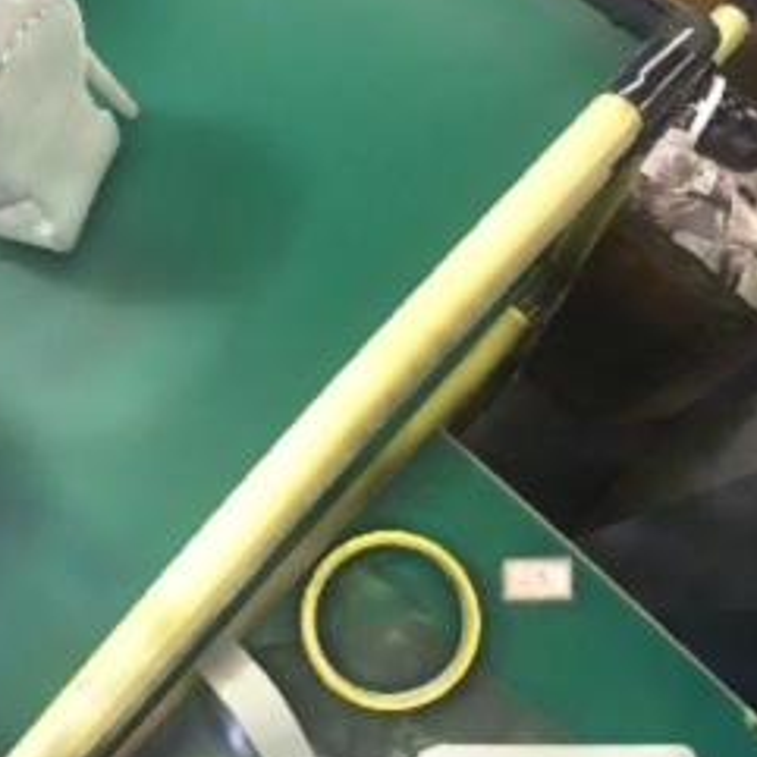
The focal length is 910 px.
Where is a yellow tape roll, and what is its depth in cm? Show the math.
Location: (353, 695)
Opposite edges: (391, 530), (391, 709)
Size in the image = 709 - 530 = 179 px
True size ≈ 8.7 cm
Depth = focal length · true size / size in the image = 910 · 8.7 / 179 = 44.2 cm
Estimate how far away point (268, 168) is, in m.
0.456
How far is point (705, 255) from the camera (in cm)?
102.0
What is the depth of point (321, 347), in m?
0.444
